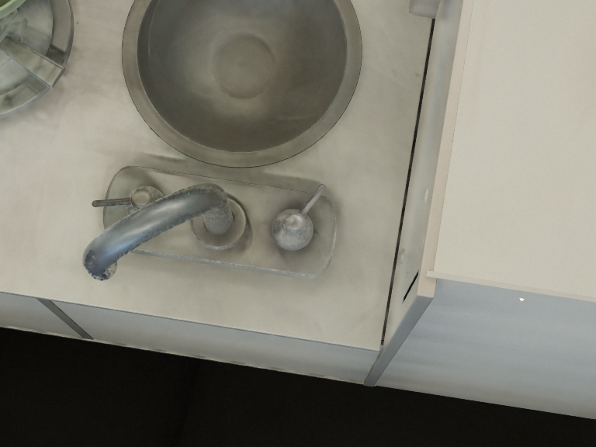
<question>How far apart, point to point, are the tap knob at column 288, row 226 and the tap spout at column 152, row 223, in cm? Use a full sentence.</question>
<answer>Going straight from the tap knob at column 288, row 226 to the tap spout at column 152, row 223 covers 13 centimeters.</answer>
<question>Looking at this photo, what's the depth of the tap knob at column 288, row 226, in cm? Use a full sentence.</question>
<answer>The camera sees the tap knob at column 288, row 226 at a depth of 135 centimeters.</answer>
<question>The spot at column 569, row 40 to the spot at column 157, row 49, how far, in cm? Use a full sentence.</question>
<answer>From the spot at column 569, row 40 to the spot at column 157, row 49 it is 48 centimeters.</answer>
